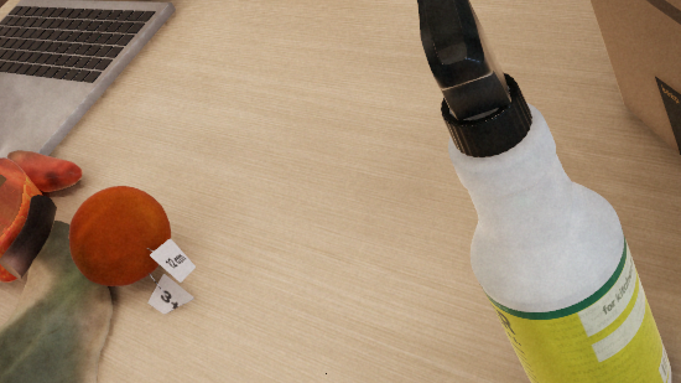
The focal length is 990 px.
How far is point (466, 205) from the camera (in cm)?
63.5
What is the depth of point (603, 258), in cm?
41.1
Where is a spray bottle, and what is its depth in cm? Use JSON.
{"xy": [591, 312], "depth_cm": 42.0}
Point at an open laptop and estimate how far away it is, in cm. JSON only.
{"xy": [16, 76], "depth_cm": 103.5}
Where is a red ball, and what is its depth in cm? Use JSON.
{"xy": [108, 226], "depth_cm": 68.7}
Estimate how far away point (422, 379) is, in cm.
55.8
